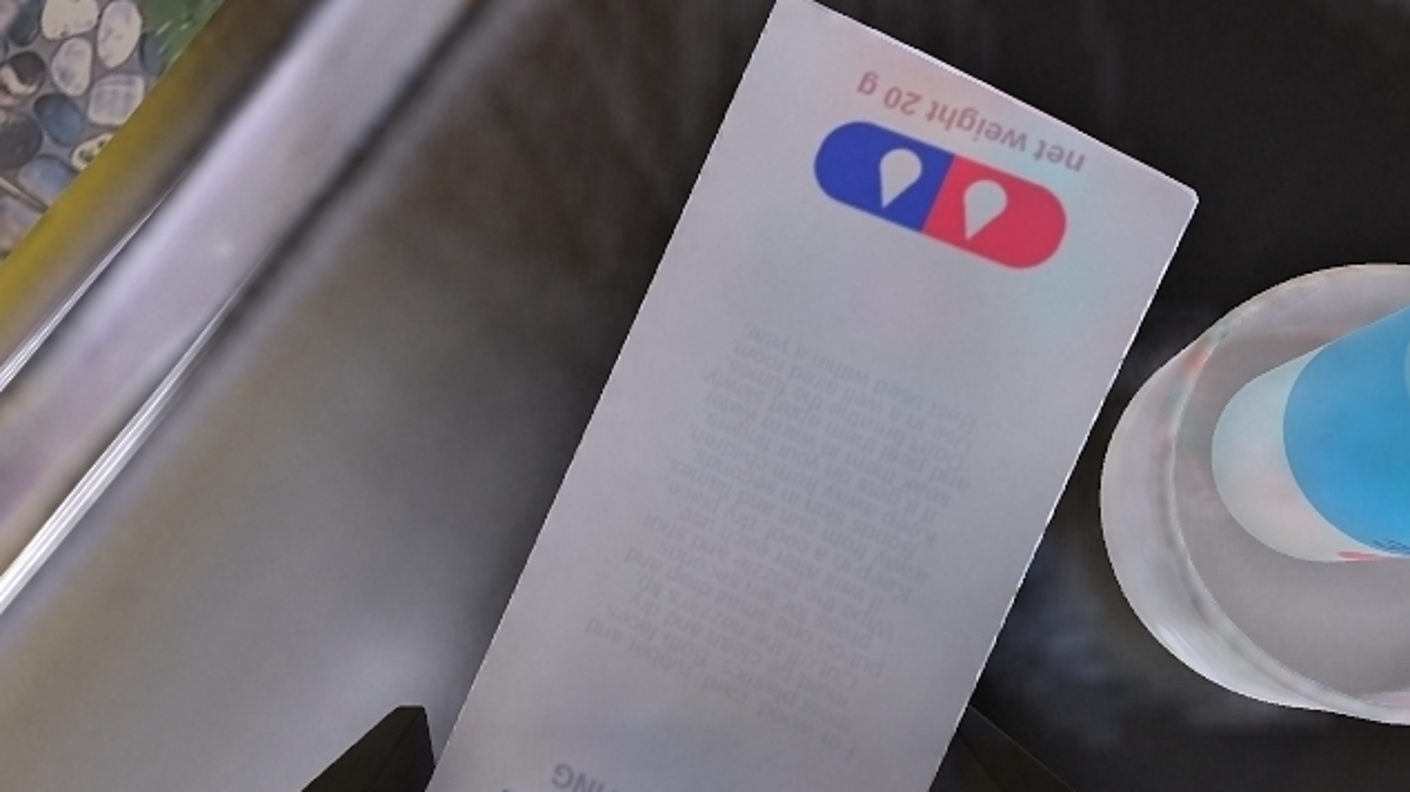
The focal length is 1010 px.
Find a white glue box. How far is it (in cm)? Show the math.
Pixel: (750, 572)
Edges: (574, 460), (991, 650)
Size in pixels = √((991 - 574)² + (650 - 460)²) = 458 px
Physical size ≈ 4.4 cm
Distance from the camera = focal length · physical size / size in pixels = 1010 · 4.4 / 458 = 9.7 cm
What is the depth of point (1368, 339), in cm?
8.5
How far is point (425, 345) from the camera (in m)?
0.130
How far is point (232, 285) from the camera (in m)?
0.132
